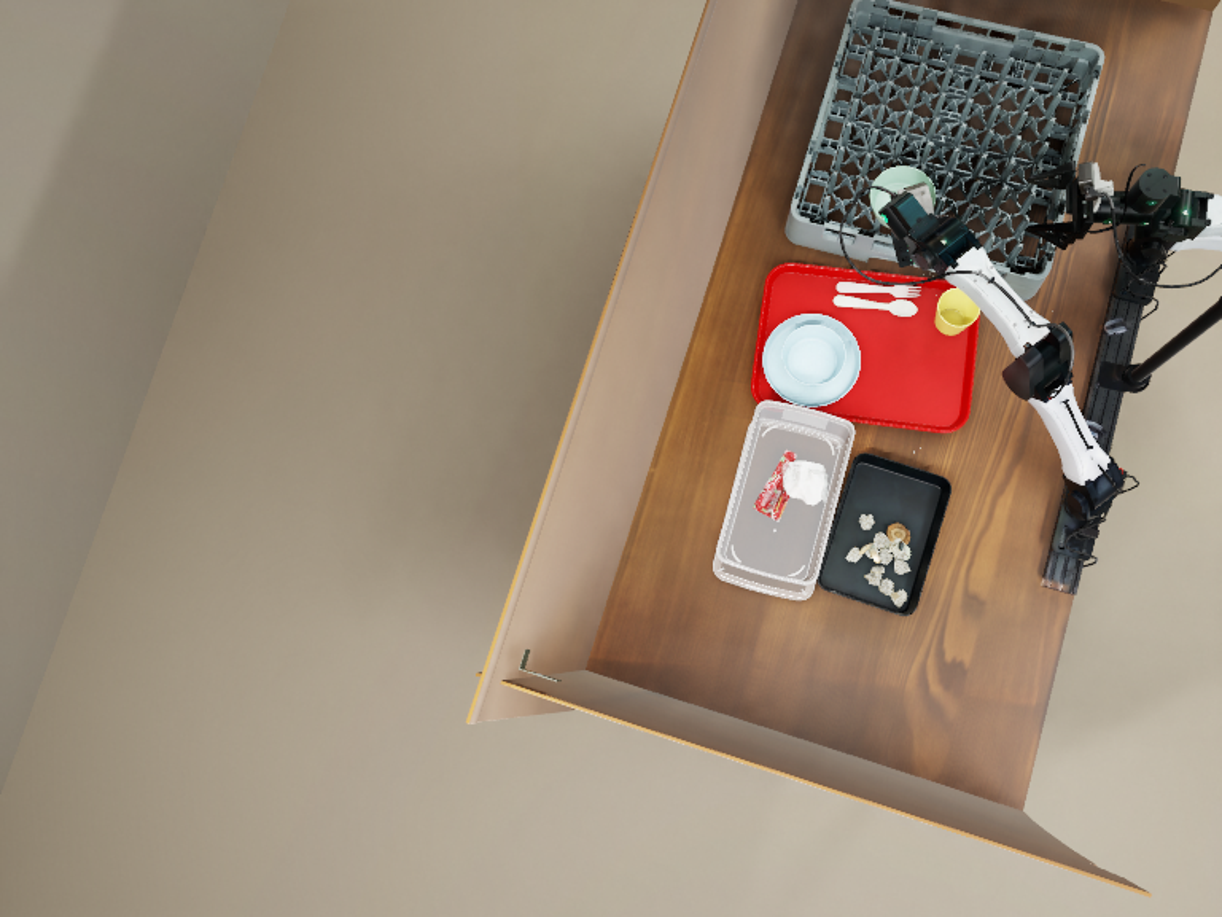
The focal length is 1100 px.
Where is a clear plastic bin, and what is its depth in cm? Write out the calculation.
Pixel: (754, 542)
Opposite edges: (763, 576), (807, 407)
Size in pixels = √((807 - 763)² + (576 - 407)²) = 175 px
Actual size ≈ 32.4 cm
Distance from the camera = focal length · actual size / size in pixels = 1100 · 32.4 / 175 = 203.7 cm
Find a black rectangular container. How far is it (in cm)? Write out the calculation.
Pixel: (915, 500)
Opposite edges: (863, 603), (906, 465)
Size in pixels = √((906 - 863)² + (603 - 465)²) = 145 px
Actual size ≈ 26.8 cm
Distance from the camera = focal length · actual size / size in pixels = 1100 · 26.8 / 145 = 203.3 cm
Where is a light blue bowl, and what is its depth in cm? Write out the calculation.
Pixel: (810, 351)
Opposite edges: (781, 355), (846, 355)
Size in pixels = 846 - 781 = 65 px
Actual size ≈ 12.1 cm
Distance from the camera = focal length · actual size / size in pixels = 1100 · 12.1 / 65 = 204.8 cm
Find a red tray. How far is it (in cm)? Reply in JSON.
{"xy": [933, 390], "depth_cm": 209.3}
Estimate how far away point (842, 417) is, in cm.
208.3
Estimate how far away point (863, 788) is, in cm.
141.0
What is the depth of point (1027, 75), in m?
2.207
